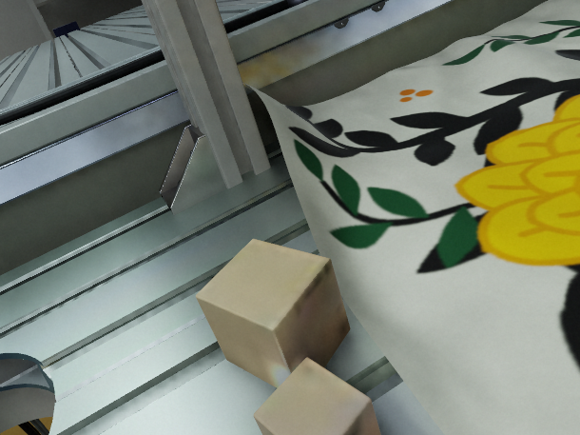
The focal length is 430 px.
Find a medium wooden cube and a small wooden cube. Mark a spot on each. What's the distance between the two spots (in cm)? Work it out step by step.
Medium wooden cube: at (301, 307), depth ≈ 11.6 cm
Small wooden cube: at (296, 421), depth ≈ 9.7 cm
Difference in the image plane ≈ 2.0 cm
Depth difference = 11.6 - 9.7 = 1.9 cm
Distance = √(difference in the image plane² + depth difference²) = √(2.0² + 1.9²) = 2.8 cm
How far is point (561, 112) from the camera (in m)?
0.193
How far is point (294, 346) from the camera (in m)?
0.116
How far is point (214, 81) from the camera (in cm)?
23.5
